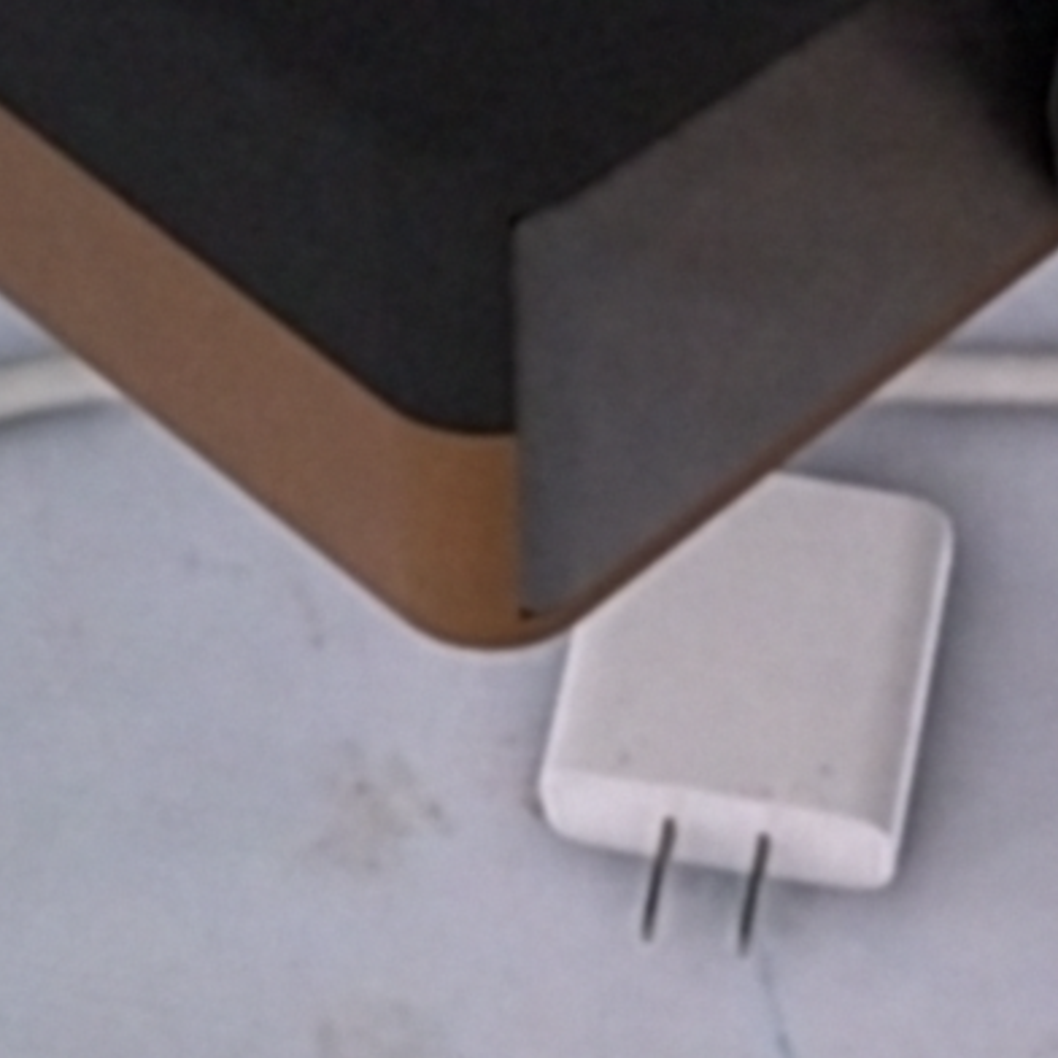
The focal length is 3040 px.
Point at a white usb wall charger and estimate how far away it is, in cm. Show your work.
Pixel: (792, 703)
Edge pixels: (564, 679), (914, 742)
Span in the image = √((914 − 564)² + (742 − 679)²) = 356 px
True span ≈ 4.7 cm
Distance from the camera = focal length × true span ÷ span in the image = 3040 × 4.7 ÷ 356 = 40.1 cm
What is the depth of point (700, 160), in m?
0.136
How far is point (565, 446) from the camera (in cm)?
14.2
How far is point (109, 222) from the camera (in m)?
0.149
